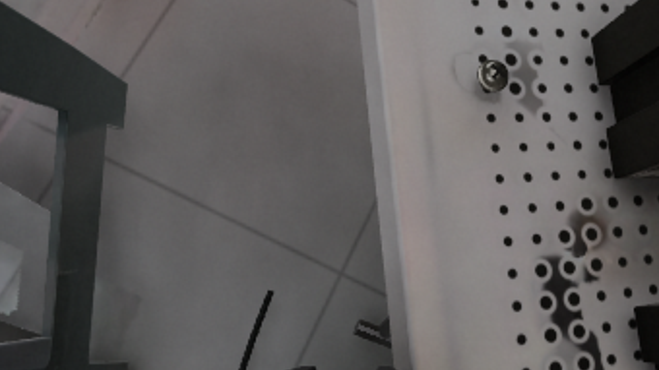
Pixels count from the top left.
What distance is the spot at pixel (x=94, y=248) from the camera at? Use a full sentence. The z-distance from the camera to the spot at pixel (x=94, y=248) is 53 cm.
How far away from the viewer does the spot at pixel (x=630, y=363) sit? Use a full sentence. The spot at pixel (x=630, y=363) has a depth from the camera of 10 cm.
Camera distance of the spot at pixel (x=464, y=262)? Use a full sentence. Looking through the camera, the spot at pixel (x=464, y=262) is about 10 cm away.
